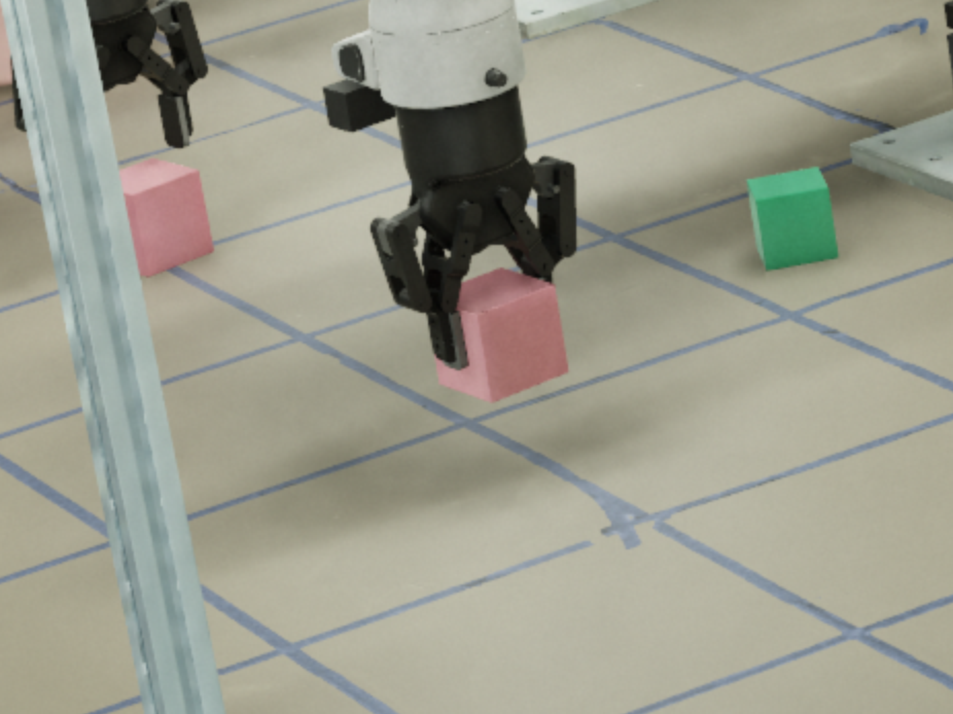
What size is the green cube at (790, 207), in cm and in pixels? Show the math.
True size ≈ 6.5 cm
Edges: (785, 173), (800, 265)
Size in the image = √((800 - 785)² + (265 - 173)²) = 93 px
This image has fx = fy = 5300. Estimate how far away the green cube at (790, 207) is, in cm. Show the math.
Depth = focal length × true size / size in the image = 5300 × 6.5 / 93 = 370.4 cm
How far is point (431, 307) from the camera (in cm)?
318.7
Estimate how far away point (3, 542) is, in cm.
326.9
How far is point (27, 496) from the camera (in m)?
3.337
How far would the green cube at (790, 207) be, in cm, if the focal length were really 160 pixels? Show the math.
Depth = focal length × true size / size in the image = 160 × 6.5 / 93 = 11.2 cm
